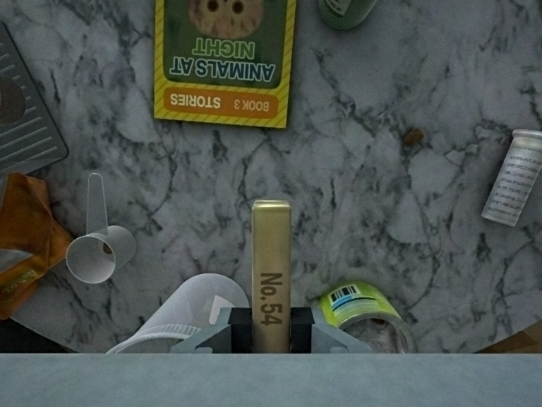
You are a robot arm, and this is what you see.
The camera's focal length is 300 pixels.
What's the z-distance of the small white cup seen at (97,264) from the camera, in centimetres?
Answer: 31.3 centimetres
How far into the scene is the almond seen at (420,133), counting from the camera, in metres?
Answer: 0.295 metres
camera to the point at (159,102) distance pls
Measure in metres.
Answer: 0.291 metres
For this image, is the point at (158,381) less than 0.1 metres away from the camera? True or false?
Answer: true
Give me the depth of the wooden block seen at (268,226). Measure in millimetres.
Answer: 116 millimetres
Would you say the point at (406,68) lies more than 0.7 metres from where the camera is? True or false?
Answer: false
